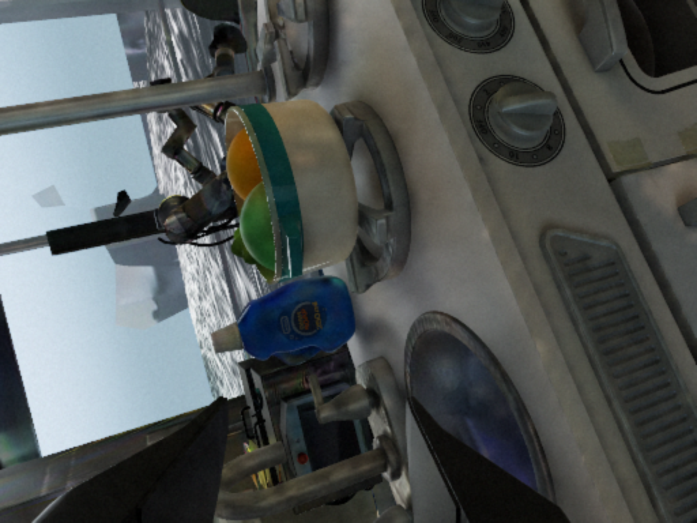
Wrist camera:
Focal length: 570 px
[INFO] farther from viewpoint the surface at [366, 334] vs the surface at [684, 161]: The surface at [366, 334]
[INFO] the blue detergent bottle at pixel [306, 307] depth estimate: 50 cm
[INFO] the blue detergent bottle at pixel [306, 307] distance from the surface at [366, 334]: 6 cm
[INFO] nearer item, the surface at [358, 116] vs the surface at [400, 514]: The surface at [358, 116]
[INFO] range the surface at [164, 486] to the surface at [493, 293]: 21 cm
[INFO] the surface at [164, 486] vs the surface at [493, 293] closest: The surface at [164, 486]
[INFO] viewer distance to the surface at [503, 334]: 30 cm
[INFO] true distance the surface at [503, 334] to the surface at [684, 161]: 16 cm
